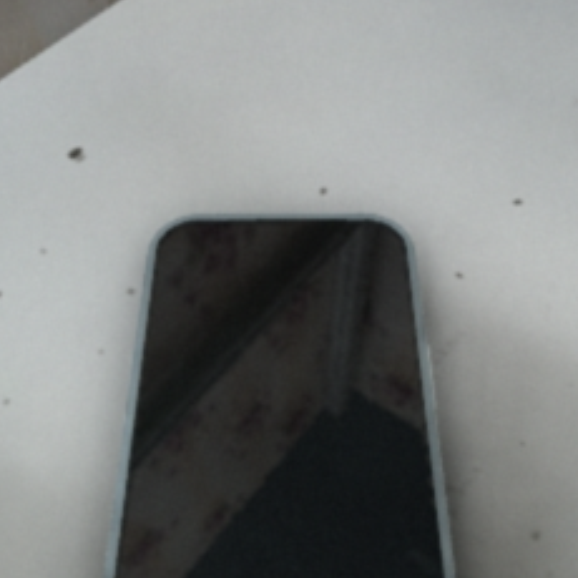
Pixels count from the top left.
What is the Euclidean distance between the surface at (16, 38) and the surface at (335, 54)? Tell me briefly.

Close to 6.3 inches.

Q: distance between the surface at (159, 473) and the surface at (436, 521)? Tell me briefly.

2.5 inches

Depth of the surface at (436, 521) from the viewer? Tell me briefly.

About 4.7 inches.

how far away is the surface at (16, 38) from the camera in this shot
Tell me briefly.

That's 12.1 inches.

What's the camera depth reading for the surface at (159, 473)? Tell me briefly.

It's about 5.0 inches away.

